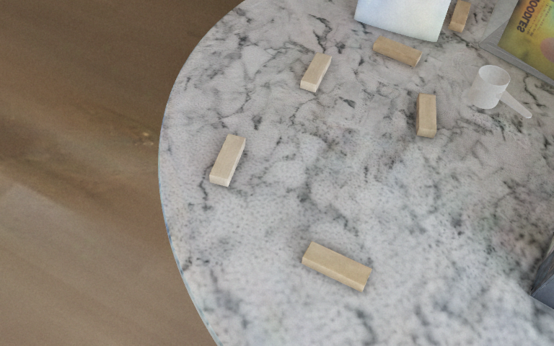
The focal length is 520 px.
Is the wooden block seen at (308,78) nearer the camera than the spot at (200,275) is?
No
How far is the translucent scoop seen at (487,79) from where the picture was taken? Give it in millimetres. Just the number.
787
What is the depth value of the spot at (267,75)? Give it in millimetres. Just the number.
795
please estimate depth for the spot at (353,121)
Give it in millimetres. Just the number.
744
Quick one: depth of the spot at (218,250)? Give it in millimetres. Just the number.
599
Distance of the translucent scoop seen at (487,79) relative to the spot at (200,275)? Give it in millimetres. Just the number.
523
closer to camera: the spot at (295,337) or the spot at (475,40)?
spot at (295,337)
